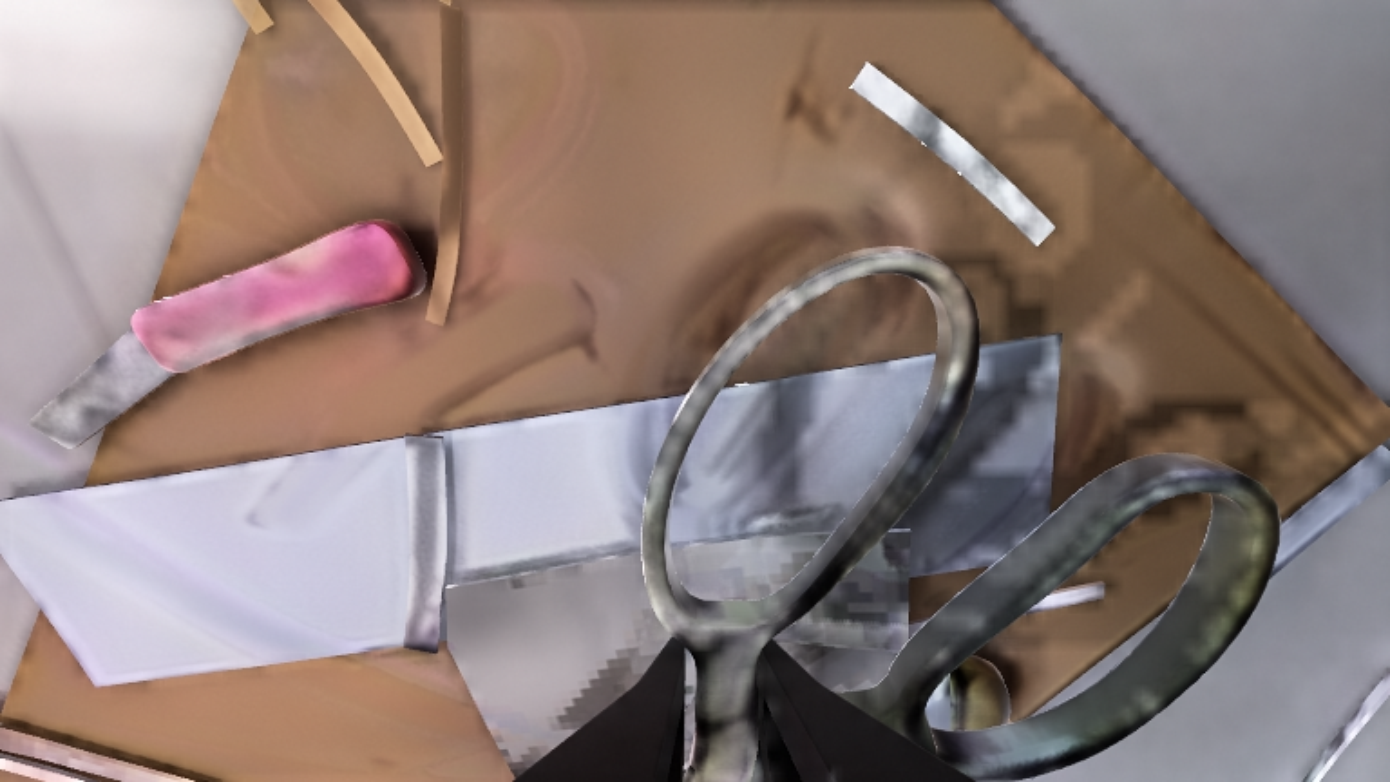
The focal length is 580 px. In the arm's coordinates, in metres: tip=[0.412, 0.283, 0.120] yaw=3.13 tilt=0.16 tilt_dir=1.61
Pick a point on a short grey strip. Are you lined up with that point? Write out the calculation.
Short grey strip: pixel (431, 476)
Spot straight below the gripper: (715, 574)
Gap right in the picture ≈ -0.077 m
Gap up in the picture ≈ 0.033 m
Picture right, in the arm's axes = (cos(yaw), sin(yaw)) = (cos(3.13), sin(3.13)) = (-1.000, 0.012)
Picture up, in the arm's axes = (-sin(yaw), cos(yaw)) = (-0.012, -1.000)
Move = gap right × picture right + gap up × picture up = -0.077 × (-1.000, 0.012) + 0.033 × (-0.012, -1.000) = (0.077, -0.034) m
Goal = tip + move = (0.412, 0.283) + (0.077, -0.034) = (0.489, 0.249) m
Length of the move = √(0.077² + (-0.034)²) = 0.084 m
Lined up (within 0.02 m)? 0.084 ≥ 0.02, so no
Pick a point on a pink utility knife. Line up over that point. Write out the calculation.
Pink utility knife: pixel (359, 272)
Spot straight below the gripper: (715, 574)
Gap right in the picture ≈ -0.082 m
Gap up in the picture ≈ 0.089 m
Picture right, in the arm's axes = (cos(yaw), sin(yaw)) = (cos(3.13), sin(3.13)) = (-1.000, 0.012)
Picture up, in the arm's axes = (-sin(yaw), cos(yaw)) = (-0.012, -1.000)
Move = gap right × picture right + gap up × picture up = -0.082 × (-1.000, 0.012) + 0.089 × (-0.012, -1.000) = (0.081, -0.090) m
Goal = tip + move = (0.412, 0.283) + (0.081, -0.090) = (0.493, 0.193) m
Length of the move = √(0.081² + (-0.090)²) = 0.121 m
Lined up before moving (within 0.02 m)? 0.121 ≥ 0.02, so no
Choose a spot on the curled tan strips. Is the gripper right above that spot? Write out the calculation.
Curled tan strips: pixel (355, 38)
Spot straight below the gripper: (715, 574)
Gap right in the picture ≈ -0.076 m
Gap up in the picture ≈ 0.135 m
Picture right, in the arm's axes = (cos(yaw), sin(yaw)) = (cos(3.13), sin(3.13)) = (-1.000, 0.012)
Picture up, in the arm's axes = (-sin(yaw), cos(yaw)) = (-0.012, -1.000)
Move = gap right × picture right + gap up × picture up = -0.076 × (-1.000, 0.012) + 0.135 × (-0.012, -1.000) = (0.074, -0.136) m
Goal = tip + move = (0.412, 0.283) + (0.074, -0.136) = (0.486, 0.147) m
Length of the move = √(0.074² + (-0.136)²) = 0.155 m
Lined up (within 0.02 m)? 0.155 ≥ 0.02, so no
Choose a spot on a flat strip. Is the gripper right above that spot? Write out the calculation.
Flat strip: pixel (1313, 511)
Spot straight below the gripper: (715, 574)
Gap right in the picture ≈ 0.178 m
Gap up in the picture ≈ 0.015 m
Picture right, in the arm's axes = (cos(yaw), sin(yaw)) = (cos(3.13), sin(3.13)) = (-1.000, 0.012)
Picture up, in the arm's axes = (-sin(yaw), cos(yaw)) = (-0.012, -1.000)
Move = gap right × picture right + gap up × picture up = 0.178 × (-1.000, 0.012) + 0.015 × (-0.012, -1.000) = (-0.178, -0.013) m
Goal = tip + move = (0.412, 0.283) + (-0.178, -0.013) = (0.234, 0.270) m
Length of the move = √((-0.178)² + (-0.013)²) = 0.178 m
Lined up (within 0.02 m)? 0.178 ≥ 0.02, so no
